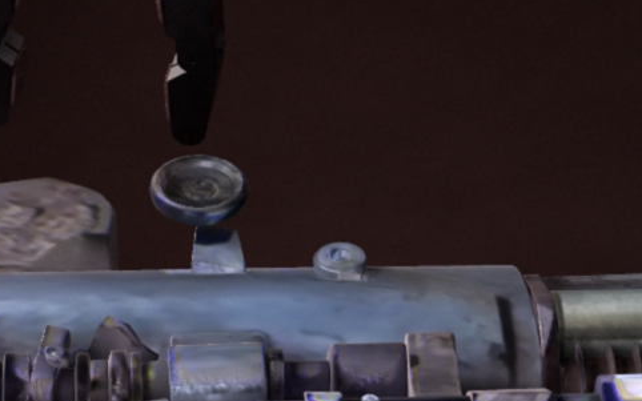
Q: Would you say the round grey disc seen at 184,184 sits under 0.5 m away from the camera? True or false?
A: False
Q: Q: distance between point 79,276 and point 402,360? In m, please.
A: Roughly 0.2 m
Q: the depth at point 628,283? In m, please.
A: Roughly 1.3 m
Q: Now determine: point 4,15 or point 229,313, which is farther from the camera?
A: Point 4,15
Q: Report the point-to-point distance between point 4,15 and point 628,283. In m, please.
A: Roughly 0.4 m
